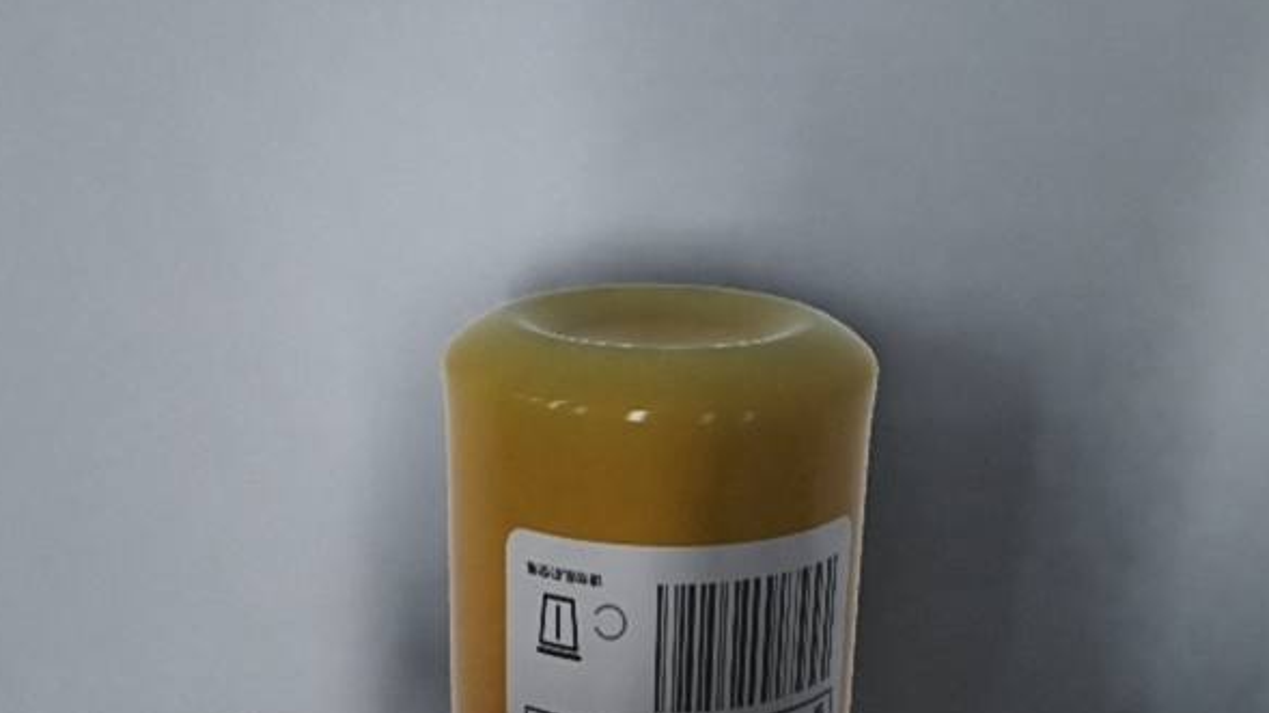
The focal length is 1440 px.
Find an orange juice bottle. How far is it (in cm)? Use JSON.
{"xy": [692, 670], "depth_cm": 16.3}
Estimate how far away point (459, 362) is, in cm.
16.7
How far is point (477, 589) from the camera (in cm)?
17.2
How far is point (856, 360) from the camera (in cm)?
16.7
